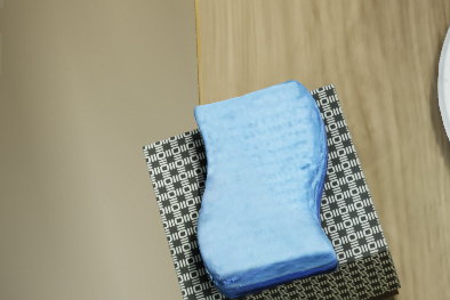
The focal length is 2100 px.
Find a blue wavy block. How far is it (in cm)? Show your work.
Position in the image: (247, 194)
Edges: (203, 194), (324, 184)
Span in pixels = sqrt((324 - 203)^2 + (194 - 184)^2) = 121 px
Real span ≈ 6.5 cm
Depth = focal length * real span / span in pixels = 2100 * 6.5 / 121 = 112.8 cm
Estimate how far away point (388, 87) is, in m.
1.221
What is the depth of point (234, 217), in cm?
110.0
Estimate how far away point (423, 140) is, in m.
1.199
